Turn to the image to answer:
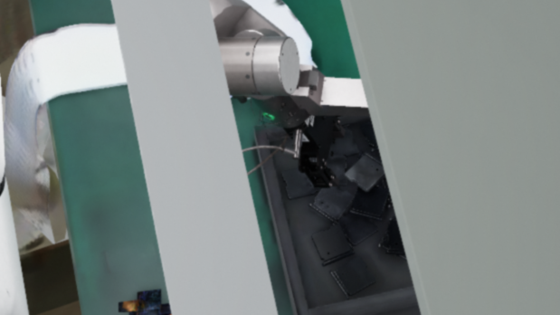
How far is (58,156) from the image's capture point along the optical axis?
7.245 ft

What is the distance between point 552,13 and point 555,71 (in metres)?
0.05

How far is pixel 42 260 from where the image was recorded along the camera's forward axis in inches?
102.17

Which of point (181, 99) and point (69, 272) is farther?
point (69, 272)

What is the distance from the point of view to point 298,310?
2090 millimetres

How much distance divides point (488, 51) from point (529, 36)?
0.104ft

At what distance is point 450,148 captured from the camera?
1261 mm

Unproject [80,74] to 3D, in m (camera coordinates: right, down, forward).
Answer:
(-0.245, -0.101, 2.253)

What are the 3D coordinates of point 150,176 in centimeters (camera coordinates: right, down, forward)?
(-9.1, 1.4, 129.7)

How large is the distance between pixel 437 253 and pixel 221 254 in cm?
15.3

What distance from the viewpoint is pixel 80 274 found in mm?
2142

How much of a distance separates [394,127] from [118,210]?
0.95 meters

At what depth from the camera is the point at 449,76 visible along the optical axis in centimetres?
128.5

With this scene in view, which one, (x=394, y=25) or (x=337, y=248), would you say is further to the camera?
(x=337, y=248)

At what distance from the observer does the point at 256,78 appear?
1862 mm

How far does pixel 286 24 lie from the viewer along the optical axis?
225.1 centimetres
